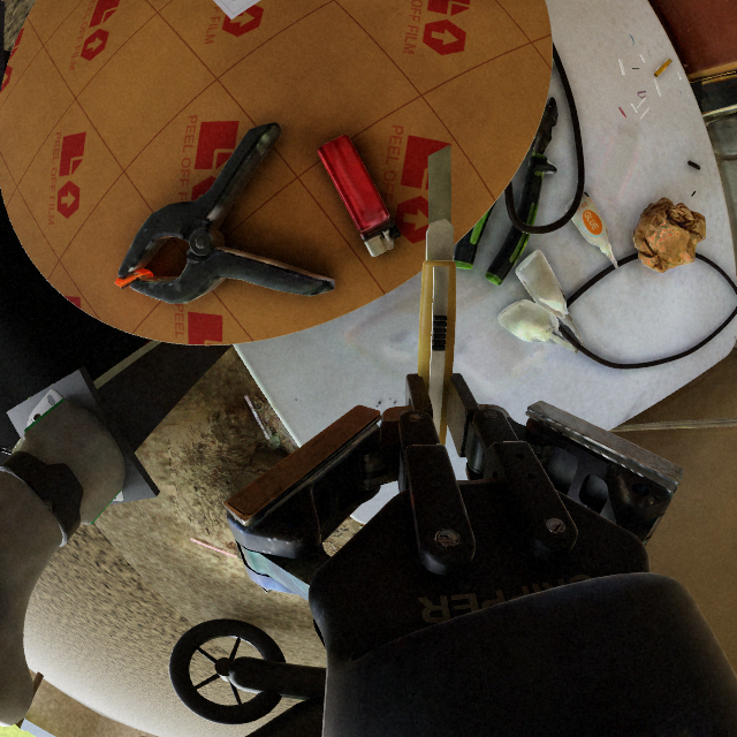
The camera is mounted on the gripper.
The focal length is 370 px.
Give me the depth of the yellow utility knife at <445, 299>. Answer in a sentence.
That's 5.7 inches.
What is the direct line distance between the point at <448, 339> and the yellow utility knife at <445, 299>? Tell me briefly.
Straight line: 0.7 inches.
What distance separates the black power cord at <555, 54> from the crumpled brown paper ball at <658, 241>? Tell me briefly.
Looks like 7.7 inches.
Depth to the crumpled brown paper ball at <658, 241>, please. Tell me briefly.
Around 9.8 inches.
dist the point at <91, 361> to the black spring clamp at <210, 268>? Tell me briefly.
Roughly 40.0 inches in a straight line.
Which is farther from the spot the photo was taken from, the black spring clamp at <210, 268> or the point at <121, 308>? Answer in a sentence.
The more distant is the point at <121, 308>.
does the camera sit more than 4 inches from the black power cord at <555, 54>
Yes.
